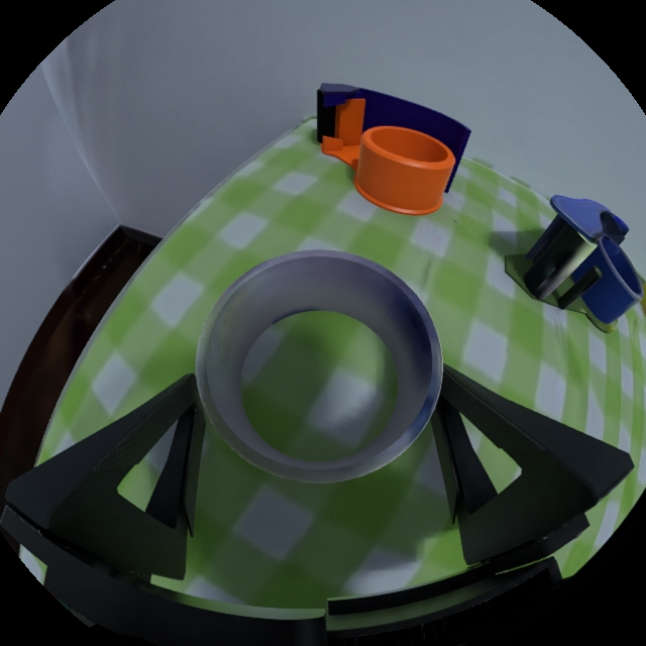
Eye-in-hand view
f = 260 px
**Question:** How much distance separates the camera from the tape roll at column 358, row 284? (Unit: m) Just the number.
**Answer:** 0.112

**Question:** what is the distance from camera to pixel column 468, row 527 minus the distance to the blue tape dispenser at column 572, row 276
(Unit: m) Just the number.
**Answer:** -0.095

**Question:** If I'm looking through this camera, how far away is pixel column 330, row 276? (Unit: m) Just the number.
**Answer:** 0.113

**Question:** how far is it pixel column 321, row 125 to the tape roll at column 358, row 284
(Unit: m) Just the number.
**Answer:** 0.197

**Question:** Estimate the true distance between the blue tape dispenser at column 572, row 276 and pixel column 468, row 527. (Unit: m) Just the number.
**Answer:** 0.225

